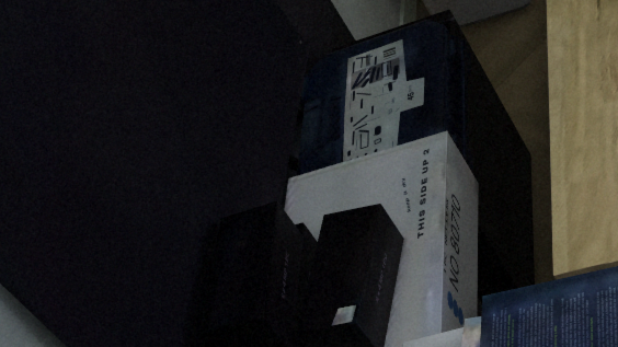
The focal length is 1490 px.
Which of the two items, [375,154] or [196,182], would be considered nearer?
[196,182]

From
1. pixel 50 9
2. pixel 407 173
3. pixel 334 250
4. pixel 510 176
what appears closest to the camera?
pixel 50 9

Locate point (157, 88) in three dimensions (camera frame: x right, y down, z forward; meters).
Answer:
(-0.207, -0.116, 2.021)

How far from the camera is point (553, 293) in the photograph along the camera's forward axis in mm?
1514

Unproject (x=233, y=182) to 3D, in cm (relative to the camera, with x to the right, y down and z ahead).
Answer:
(-10.7, 1.3, 212.4)

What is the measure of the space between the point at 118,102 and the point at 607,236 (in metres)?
0.653

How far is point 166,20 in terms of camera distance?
209.7 centimetres

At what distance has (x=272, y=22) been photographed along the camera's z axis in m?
2.387

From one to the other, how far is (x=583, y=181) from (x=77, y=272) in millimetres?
606

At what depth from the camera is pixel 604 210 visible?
67.64 inches

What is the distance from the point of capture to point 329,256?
197.6cm

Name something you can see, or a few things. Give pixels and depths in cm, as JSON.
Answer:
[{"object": "black box", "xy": [369, 273], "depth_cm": 192.8}]

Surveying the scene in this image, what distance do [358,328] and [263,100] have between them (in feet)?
1.723

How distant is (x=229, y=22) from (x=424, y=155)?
372 mm

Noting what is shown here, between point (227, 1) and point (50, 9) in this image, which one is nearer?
point (50, 9)

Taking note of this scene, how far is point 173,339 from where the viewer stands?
73.68 inches

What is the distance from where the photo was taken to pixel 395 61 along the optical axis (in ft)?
8.074

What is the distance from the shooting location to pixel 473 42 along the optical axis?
319.4 cm
